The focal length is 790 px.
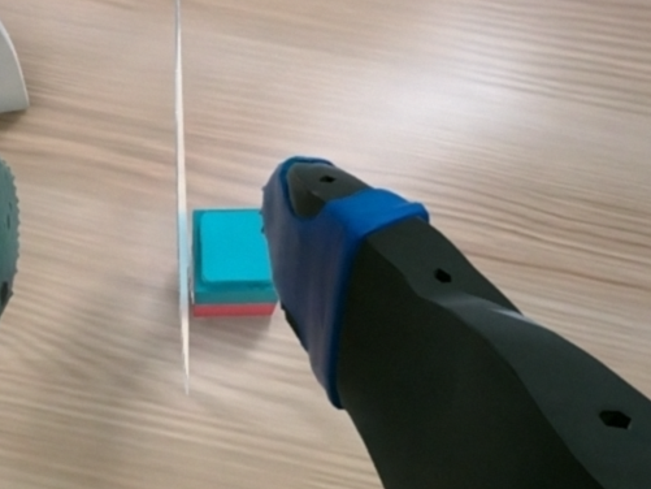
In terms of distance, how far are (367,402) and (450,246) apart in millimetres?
23

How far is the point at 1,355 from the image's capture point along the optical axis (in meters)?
0.297

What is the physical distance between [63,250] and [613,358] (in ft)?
0.743

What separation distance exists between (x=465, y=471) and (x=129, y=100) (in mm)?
294

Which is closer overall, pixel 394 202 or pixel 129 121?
pixel 394 202

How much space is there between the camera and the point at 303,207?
101 mm

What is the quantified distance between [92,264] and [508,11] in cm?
22.8

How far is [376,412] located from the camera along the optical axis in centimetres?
9.8

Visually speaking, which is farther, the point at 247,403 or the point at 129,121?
the point at 129,121

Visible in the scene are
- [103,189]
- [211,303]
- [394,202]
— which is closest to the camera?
[394,202]

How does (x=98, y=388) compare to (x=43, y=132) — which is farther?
(x=43, y=132)

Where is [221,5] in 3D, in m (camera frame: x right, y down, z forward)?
(-0.049, -0.112, 0.364)

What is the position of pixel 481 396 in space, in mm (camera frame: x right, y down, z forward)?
(13, 13, 73)

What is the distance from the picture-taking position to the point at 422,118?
0.361 metres

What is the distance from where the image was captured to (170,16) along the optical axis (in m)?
0.358

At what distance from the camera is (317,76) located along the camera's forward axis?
0.360 metres

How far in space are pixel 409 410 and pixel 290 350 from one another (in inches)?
9.09

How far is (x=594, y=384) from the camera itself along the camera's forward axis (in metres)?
0.066

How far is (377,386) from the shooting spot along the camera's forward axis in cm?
9.6

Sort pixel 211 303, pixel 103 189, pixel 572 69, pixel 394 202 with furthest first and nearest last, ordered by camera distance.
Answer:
1. pixel 572 69
2. pixel 103 189
3. pixel 211 303
4. pixel 394 202

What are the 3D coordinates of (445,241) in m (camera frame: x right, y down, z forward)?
(0.013, 0.000, 0.091)

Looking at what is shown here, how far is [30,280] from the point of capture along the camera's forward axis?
1.011 feet

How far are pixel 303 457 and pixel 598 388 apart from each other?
252 millimetres
